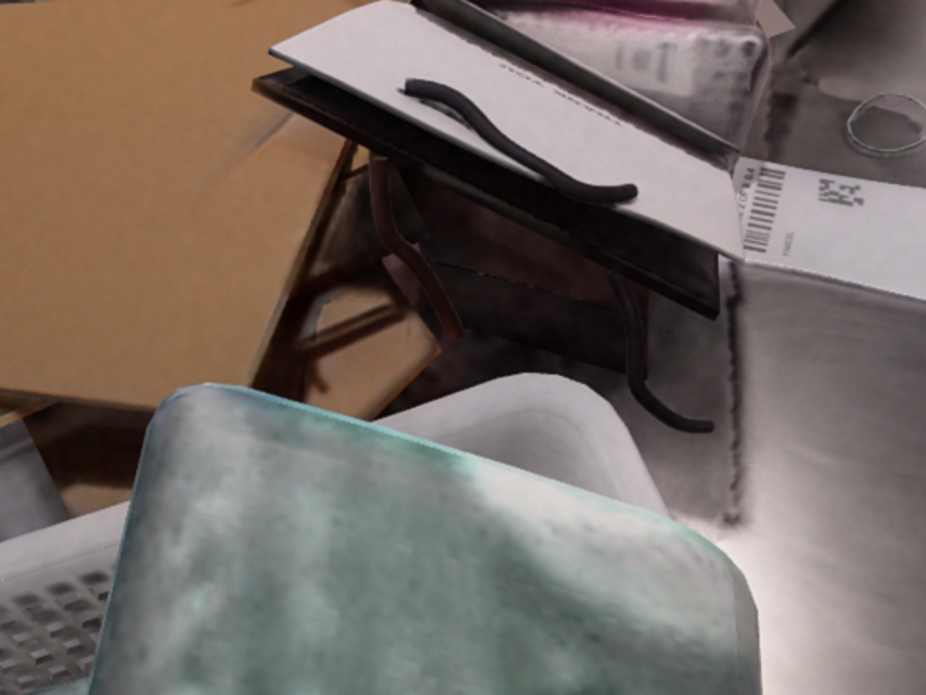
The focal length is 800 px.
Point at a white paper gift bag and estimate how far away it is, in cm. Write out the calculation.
Pixel: (590, 218)
Edge pixels: (276, 71), (719, 311)
Size in the image = sqrt((719 - 276)^2 + (311 - 71)^2) = 504 px
Real size ≈ 17.1 cm
Distance from the camera = focal length * real size / size in the image = 800 * 17.1 / 504 = 27.1 cm
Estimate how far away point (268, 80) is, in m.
0.264
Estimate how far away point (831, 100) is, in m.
0.476
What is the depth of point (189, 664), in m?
0.082
